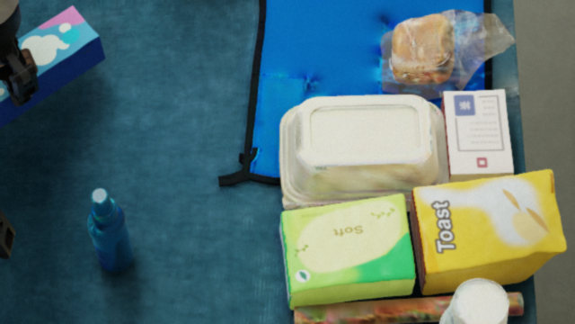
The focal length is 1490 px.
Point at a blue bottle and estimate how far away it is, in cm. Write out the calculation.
Position in the image: (113, 241)
Edges: (89, 233), (126, 225)
Apparent size = √((126 - 89)² + (233 - 225)²) = 38 px
Actual size ≈ 3.9 cm
Depth = focal length · actual size / apparent size = 1490 · 3.9 / 38 = 152.9 cm
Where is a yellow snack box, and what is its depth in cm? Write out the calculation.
Position in the image: (468, 225)
Edges: (413, 242), (560, 222)
Apparent size = √((560 - 413)² + (242 - 222)²) = 148 px
Actual size ≈ 15.6 cm
Depth = focal length · actual size / apparent size = 1490 · 15.6 / 148 = 157.1 cm
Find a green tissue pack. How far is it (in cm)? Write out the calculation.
Position in the image: (340, 253)
Edges: (283, 259), (411, 243)
Apparent size = √((411 - 283)² + (259 - 243)²) = 129 px
Actual size ≈ 13.4 cm
Depth = focal length · actual size / apparent size = 1490 · 13.4 / 129 = 154.8 cm
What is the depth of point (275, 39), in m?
1.751
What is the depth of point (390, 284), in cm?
155.1
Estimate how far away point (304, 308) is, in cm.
157.3
